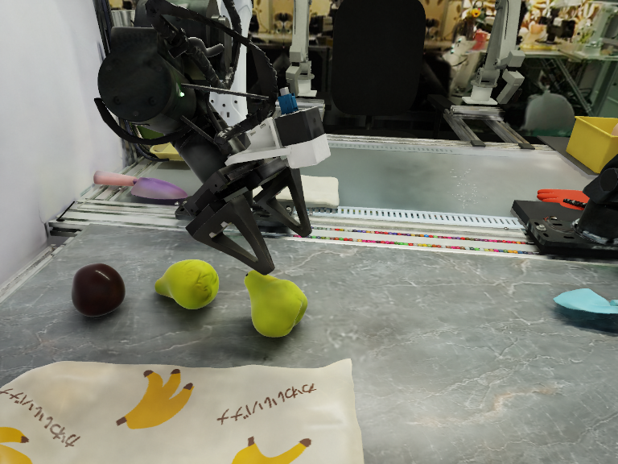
please estimate depth for the yellow-green pear at [191, 279]
0.449 m
Estimate depth: point [296, 80].
1.103 m
Say which is more distant from the camera: the green pear at [282, 313] or point [27, 407].
the green pear at [282, 313]
What is the depth value of point [438, 301]?
0.507 m
Is the purple scoop at [161, 187] farther from the camera than the dark purple mangosteen at [92, 287], or is it the other way around?
the purple scoop
Point [191, 413] further away than the light blue trowel at [595, 302]? Answer yes or no.
no
